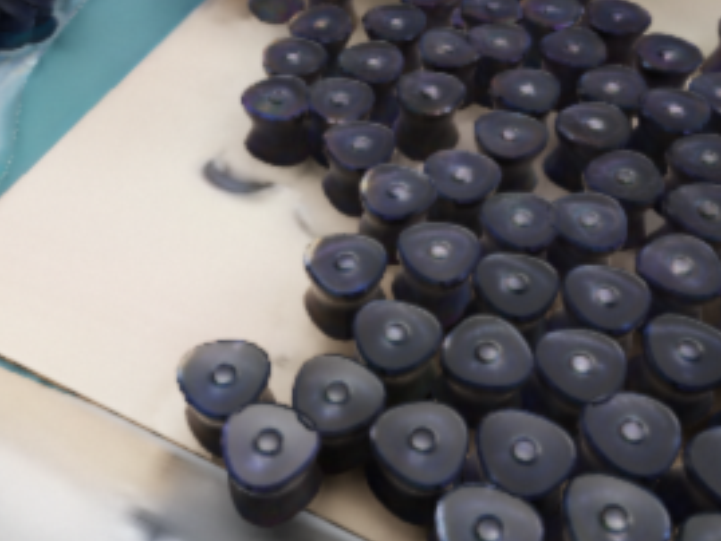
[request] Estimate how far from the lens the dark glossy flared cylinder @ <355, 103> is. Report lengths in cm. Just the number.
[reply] 26.5
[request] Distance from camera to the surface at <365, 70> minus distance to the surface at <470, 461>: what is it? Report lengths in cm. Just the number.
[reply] 7.3
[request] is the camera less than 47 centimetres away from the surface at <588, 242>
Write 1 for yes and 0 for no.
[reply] 1
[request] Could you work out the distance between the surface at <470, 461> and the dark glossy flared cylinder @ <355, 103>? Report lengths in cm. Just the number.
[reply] 12.3
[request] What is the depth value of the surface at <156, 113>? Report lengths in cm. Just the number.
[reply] 29.1
